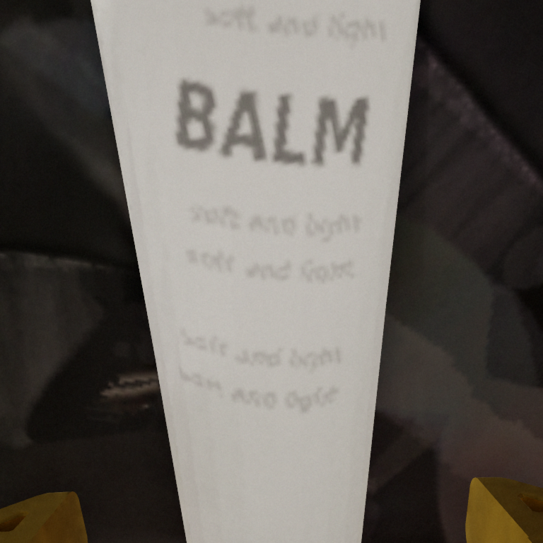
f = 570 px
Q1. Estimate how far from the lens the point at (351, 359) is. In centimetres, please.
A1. 8.1 centimetres

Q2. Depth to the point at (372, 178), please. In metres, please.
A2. 0.076 metres

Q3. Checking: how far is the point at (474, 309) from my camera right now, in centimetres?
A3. 9.3 centimetres

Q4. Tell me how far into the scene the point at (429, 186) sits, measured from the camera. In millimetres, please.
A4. 85 millimetres

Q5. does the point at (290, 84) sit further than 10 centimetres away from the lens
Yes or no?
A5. no

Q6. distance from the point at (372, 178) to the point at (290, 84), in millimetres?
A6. 16 millimetres

